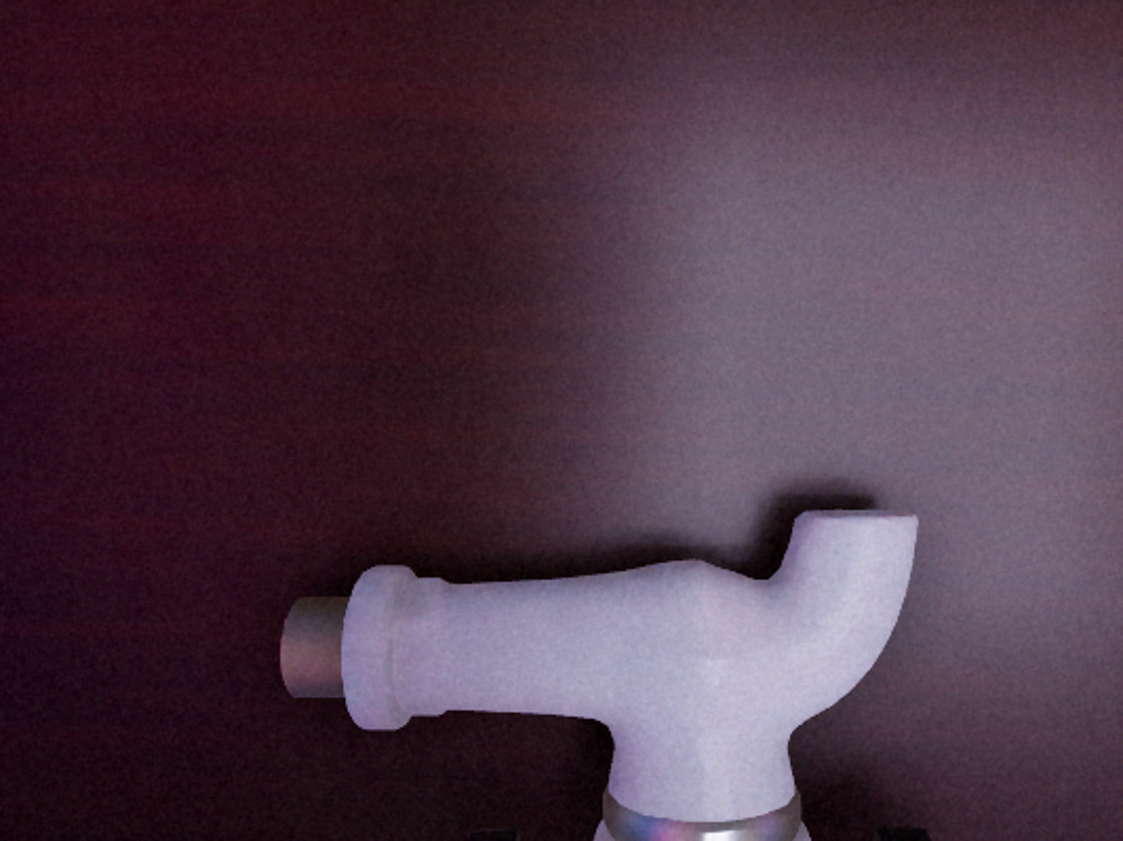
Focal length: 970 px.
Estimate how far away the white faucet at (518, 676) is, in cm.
16.0
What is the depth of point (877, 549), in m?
0.157
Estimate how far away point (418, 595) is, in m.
0.166
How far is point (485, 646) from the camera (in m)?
0.159
